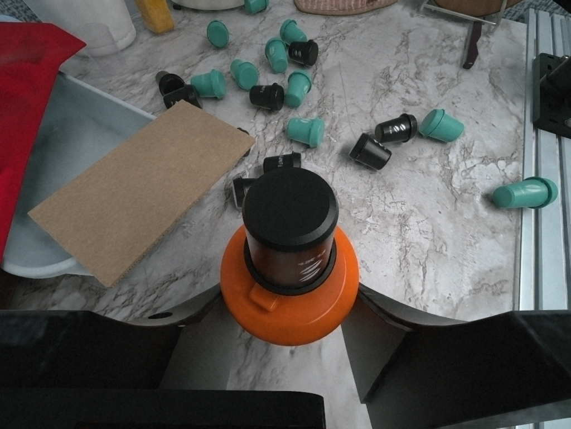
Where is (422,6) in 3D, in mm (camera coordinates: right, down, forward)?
(286, -431, 442)

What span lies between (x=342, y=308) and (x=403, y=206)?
20.2cm

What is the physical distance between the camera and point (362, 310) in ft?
0.296

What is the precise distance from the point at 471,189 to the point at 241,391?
33.5cm

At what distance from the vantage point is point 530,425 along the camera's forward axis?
170 millimetres

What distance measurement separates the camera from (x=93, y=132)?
0.922ft

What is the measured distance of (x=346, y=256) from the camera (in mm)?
97

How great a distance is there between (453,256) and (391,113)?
217 millimetres

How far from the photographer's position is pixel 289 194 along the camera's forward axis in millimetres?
55

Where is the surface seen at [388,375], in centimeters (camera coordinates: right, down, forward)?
(3.7, 5.7, 7.5)

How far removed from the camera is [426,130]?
27.9 centimetres

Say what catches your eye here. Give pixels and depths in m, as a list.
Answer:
- black coffee capsule [402,125]: 0.263 m
- black container [281,209]: 0.053 m

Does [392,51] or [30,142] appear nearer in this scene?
[30,142]

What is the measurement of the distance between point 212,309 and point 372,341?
64 millimetres

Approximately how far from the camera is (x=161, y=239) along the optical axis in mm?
223

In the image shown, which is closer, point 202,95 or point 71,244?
point 71,244

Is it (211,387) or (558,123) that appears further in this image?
(558,123)

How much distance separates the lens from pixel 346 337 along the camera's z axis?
0.383 ft
